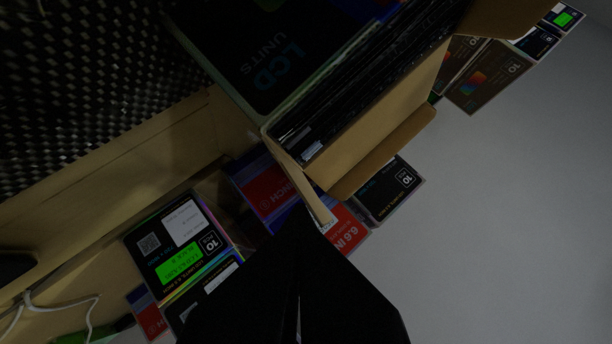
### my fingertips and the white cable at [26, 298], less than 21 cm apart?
No

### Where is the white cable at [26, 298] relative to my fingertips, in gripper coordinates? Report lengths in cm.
Left: 27.7 cm; down: 14.1 cm; forward: 3.3 cm

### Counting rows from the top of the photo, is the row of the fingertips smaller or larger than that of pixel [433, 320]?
Smaller

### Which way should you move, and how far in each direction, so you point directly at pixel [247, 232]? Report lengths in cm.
Left: 11.9 cm; down: 26.9 cm

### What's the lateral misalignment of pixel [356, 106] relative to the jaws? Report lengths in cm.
Right: 4.3 cm

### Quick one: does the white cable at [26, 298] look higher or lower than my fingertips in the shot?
Lower

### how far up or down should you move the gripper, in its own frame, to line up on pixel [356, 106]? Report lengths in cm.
Up: 3.7 cm

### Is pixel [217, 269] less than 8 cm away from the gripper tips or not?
No

